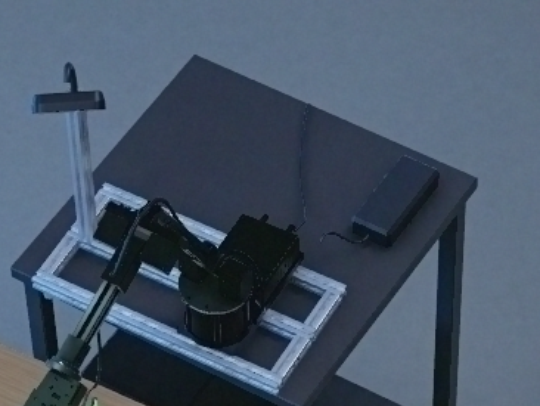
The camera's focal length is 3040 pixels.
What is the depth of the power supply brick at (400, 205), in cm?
418.0
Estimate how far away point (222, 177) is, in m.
4.25
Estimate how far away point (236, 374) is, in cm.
403.3
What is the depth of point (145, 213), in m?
3.71
